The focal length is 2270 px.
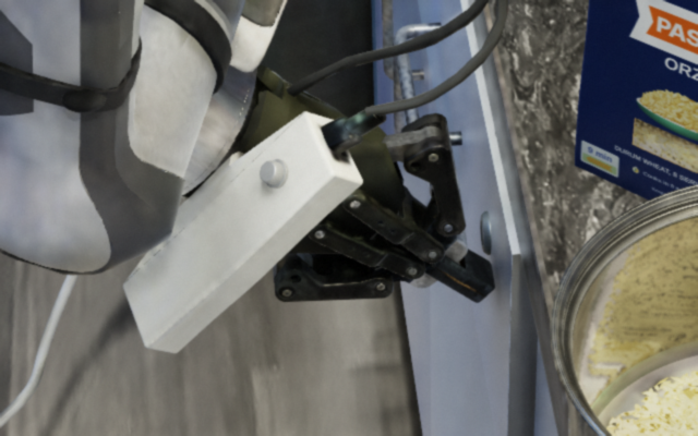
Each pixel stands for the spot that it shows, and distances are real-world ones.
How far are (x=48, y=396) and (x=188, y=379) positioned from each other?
133mm

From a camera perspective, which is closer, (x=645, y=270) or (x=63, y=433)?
(x=645, y=270)

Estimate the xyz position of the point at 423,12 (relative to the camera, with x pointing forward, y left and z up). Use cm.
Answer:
(146.6, -4.8, 13.3)

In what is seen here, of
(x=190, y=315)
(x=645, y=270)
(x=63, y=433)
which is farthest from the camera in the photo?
(x=63, y=433)

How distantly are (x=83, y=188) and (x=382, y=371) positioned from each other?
4.332 feet

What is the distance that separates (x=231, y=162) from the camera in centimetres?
102.5

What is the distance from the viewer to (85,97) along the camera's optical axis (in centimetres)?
80.6

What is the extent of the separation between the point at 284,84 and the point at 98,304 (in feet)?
3.98

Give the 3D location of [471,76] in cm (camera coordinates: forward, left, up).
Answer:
(119.6, -6.5, 7.4)

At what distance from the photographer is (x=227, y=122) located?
102.9 centimetres

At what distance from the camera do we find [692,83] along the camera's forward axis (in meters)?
0.98

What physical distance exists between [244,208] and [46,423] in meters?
1.18

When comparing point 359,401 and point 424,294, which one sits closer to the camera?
point 424,294

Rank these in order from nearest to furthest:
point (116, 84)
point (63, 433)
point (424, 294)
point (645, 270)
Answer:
point (116, 84) → point (645, 270) → point (424, 294) → point (63, 433)

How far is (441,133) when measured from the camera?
109.0 cm

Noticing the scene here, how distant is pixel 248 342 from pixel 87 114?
54.67 inches

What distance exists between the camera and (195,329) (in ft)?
3.37

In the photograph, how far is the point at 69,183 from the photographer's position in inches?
34.03

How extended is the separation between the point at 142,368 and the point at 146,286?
1.16 meters

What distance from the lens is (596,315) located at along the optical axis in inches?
34.99

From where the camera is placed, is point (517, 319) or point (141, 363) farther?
point (141, 363)

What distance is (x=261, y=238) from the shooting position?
988mm

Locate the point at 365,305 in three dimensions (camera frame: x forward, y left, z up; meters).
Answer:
(2.238, -0.017, -0.086)
